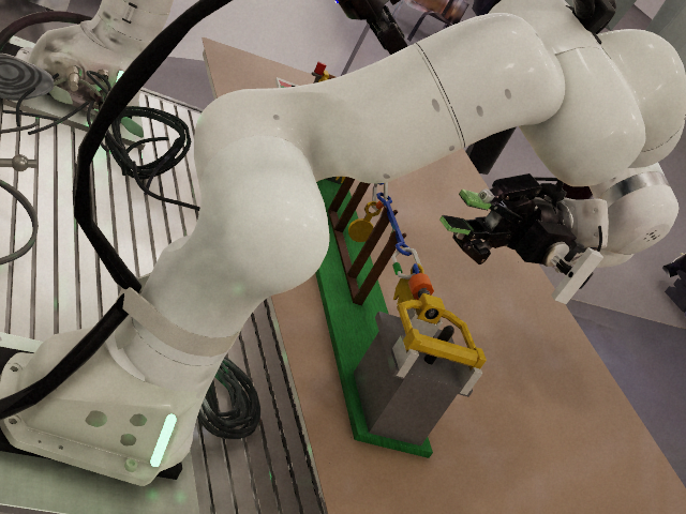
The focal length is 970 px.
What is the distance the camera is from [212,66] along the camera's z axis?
1.799 meters

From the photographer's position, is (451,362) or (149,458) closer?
(149,458)

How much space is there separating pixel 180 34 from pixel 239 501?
0.557m

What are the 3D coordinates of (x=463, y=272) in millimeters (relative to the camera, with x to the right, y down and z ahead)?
(196, 25, 1588)

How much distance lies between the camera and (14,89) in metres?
1.552

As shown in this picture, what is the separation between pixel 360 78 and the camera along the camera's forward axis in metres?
0.905

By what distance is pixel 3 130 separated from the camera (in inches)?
57.42

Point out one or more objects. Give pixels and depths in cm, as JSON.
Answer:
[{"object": "link", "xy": [396, 227], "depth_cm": 128.5}, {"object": "round tag", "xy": [358, 235], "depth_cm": 139.7}, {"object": "handle", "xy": [416, 343], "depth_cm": 105.7}]

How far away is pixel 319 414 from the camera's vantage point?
43.95 inches

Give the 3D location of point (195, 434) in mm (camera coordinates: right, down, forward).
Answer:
(-178, 214, 1173)

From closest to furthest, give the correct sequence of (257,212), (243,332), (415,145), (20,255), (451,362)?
(257,212) → (415,145) → (451,362) → (20,255) → (243,332)

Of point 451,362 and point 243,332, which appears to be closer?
point 451,362

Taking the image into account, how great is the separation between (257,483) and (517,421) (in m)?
0.365

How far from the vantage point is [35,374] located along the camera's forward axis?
100.7 centimetres

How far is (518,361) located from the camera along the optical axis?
1433 mm

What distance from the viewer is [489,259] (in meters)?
1.674

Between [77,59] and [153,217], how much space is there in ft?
1.066

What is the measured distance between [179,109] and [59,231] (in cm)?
58.4
